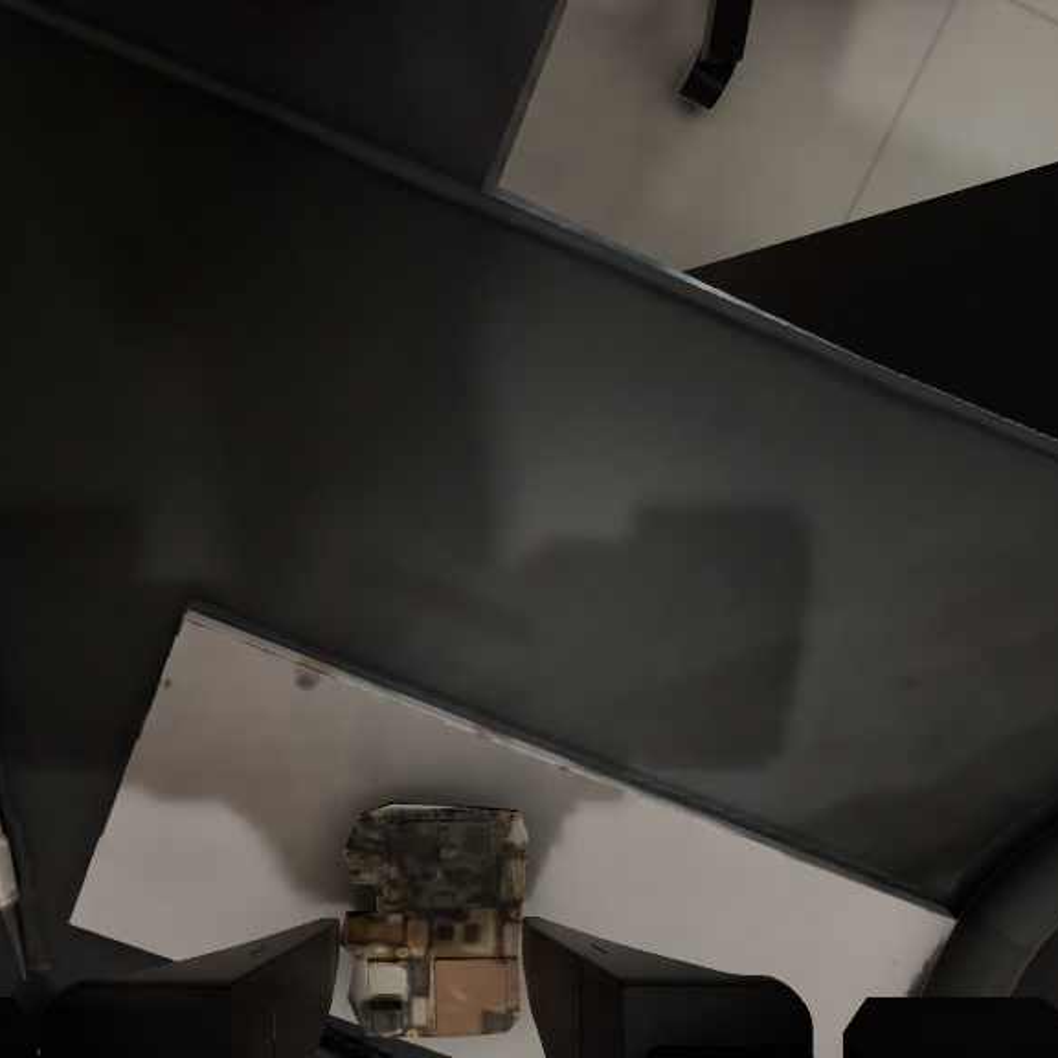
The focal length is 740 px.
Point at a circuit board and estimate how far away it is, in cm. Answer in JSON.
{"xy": [425, 979], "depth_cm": 18.4}
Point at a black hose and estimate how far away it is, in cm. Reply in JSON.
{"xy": [1027, 919], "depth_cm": 18.2}
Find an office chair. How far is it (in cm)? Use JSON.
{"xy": [704, 68], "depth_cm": 75.8}
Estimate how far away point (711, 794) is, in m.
0.19
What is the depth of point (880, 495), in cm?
17.1
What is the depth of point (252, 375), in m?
0.16
